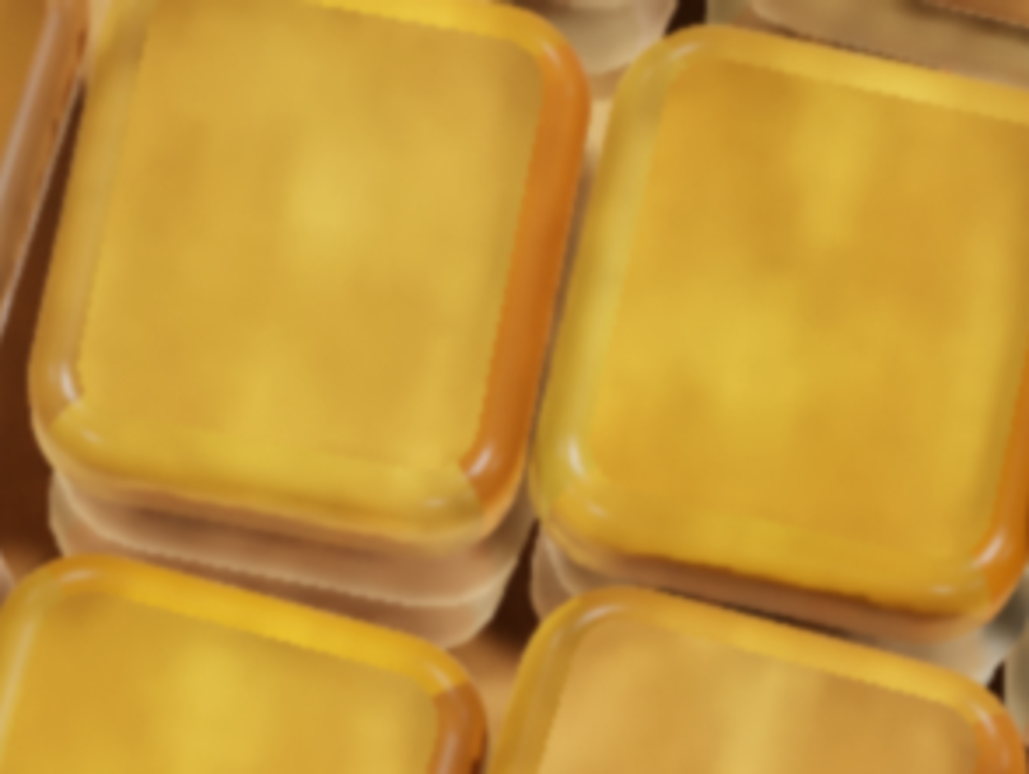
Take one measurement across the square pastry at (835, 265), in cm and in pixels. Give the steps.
Physical size ≈ 5.5 cm
Edge pixels: (759, 609), (881, 60)
Size in pixels = √((881 - 759)² + (609 - 60)²) = 562 px
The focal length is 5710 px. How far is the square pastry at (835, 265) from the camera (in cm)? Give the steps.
Distance from the camera = focal length · physical size / size in pixels = 5710 · 5.5 / 562 = 55.9 cm
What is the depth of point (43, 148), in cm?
56.1
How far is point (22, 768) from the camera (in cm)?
54.2
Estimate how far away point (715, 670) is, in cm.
53.8
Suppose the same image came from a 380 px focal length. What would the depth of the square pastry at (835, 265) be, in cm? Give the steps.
Distance from the camera = focal length · physical size / size in pixels = 380 · 5.5 / 562 = 3.7 cm
